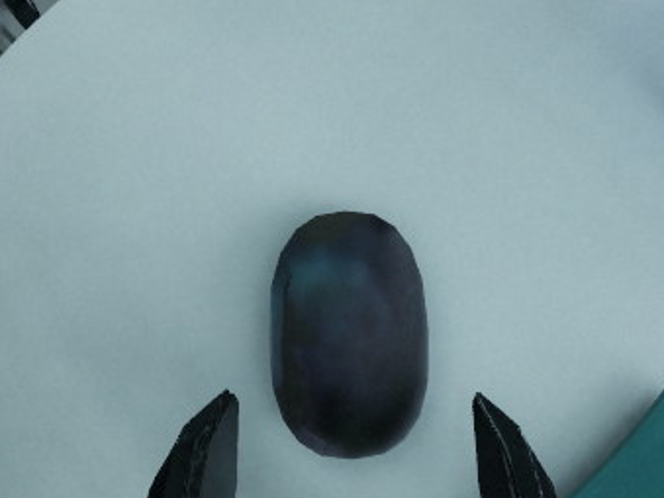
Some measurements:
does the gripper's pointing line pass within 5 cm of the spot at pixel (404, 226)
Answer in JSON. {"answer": true}
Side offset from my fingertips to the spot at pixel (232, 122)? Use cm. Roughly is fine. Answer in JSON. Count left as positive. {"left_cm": 7}
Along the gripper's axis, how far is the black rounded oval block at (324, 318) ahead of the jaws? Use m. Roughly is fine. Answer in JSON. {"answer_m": 0.02}
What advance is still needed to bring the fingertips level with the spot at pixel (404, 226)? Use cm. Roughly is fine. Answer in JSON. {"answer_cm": 8}
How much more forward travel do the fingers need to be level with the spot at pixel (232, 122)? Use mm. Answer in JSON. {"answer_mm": 121}
